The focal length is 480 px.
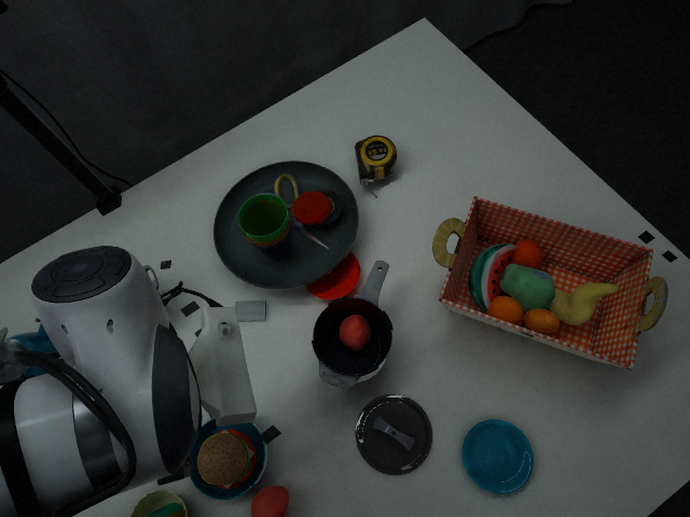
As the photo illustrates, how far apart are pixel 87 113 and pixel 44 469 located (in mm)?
1173

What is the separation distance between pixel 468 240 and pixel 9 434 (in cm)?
62.4

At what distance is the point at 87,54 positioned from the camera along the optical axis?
3.649 feet

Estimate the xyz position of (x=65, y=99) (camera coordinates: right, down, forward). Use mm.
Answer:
(-684, -389, 1184)

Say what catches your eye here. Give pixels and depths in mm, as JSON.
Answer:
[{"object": "tangerine", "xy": [530, 259], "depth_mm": 744}, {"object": "small teal plate", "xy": [504, 453], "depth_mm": 691}, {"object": "large grey dish", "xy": [259, 274], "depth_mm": 811}, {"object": "black pot lid", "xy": [395, 423], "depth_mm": 710}]

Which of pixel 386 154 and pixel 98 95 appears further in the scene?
pixel 98 95

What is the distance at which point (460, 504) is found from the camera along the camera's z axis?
2.211 feet

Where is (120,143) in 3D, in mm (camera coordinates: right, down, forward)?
(-637, -325, 1372)

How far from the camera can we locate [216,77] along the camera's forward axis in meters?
1.332

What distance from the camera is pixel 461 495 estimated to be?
67.8cm

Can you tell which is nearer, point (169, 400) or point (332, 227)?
point (169, 400)

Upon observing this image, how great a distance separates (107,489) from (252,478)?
429 millimetres

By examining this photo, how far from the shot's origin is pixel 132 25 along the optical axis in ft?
3.696

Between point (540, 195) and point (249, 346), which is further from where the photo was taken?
point (540, 195)

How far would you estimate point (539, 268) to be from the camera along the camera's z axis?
79.1 cm

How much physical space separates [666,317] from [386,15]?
1229 millimetres

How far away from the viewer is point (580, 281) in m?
0.778

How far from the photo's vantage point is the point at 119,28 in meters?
1.110
